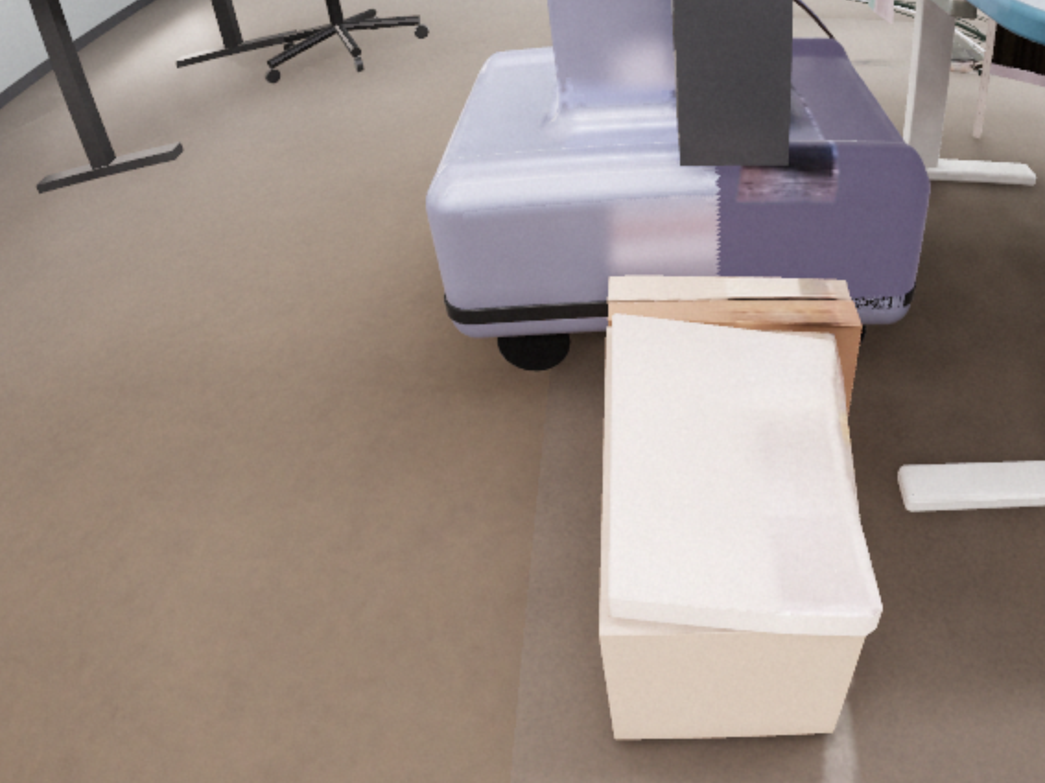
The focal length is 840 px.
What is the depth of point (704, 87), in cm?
93.6
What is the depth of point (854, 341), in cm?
104.6
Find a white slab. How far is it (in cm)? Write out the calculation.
Position in the image: (730, 489)
Endpoints: (610, 472), (849, 476)
Apparent size = √((849 - 610)² + (476 - 472)²) = 239 px
Real size ≈ 24.3 cm
Distance from the camera = focal length · real size / apparent size = 840 · 24.3 / 239 = 85.4 cm
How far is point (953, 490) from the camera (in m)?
1.090
